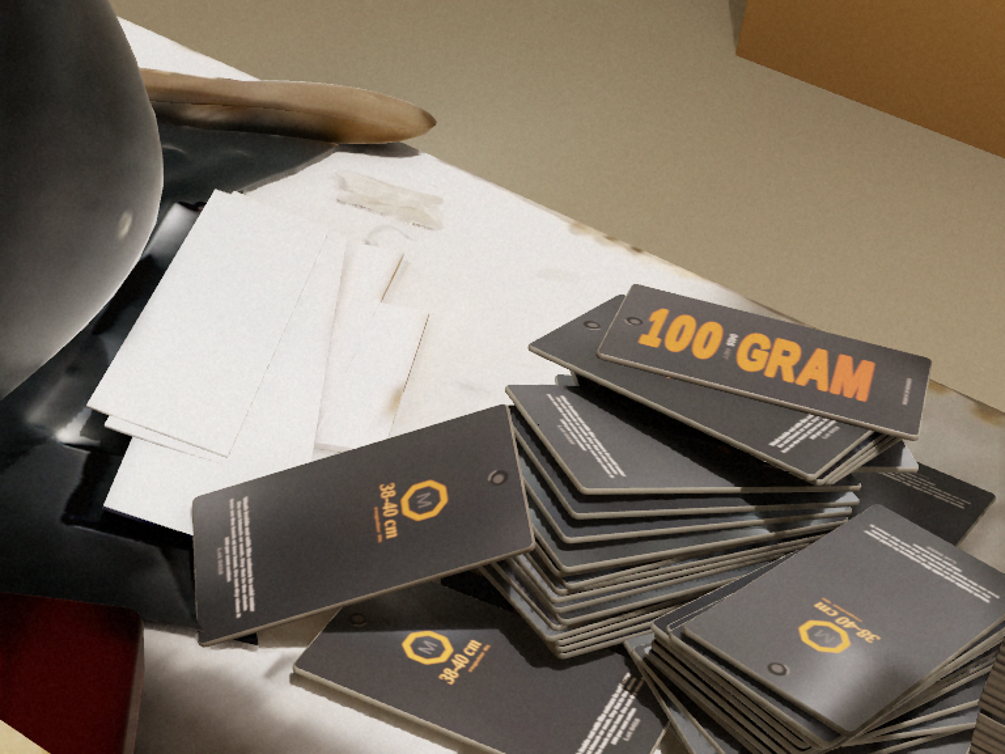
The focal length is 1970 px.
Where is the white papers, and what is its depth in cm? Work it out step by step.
Pixel: (268, 354)
Edges: (128, 335), (391, 430)
Size in pixels = √((391 − 128)² + (430 − 335)²) = 280 px
Actual size ≈ 8.4 cm
Distance = focal length × actual size / size in pixels = 1970 × 8.4 / 280 = 59.1 cm
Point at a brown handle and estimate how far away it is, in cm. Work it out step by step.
Pixel: (316, 104)
Edges: (283, 135), (289, 81)
Size in pixels = √((289 − 283)² + (135 − 81)²) = 54 px
Actual size ≈ 2.2 cm
Distance = focal length × actual size / size in pixels = 1970 × 2.2 / 54 = 80.3 cm
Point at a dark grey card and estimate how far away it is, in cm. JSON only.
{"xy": [895, 631], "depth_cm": 48.8}
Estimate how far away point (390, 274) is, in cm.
67.5
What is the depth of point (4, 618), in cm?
46.7
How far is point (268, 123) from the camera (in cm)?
75.0
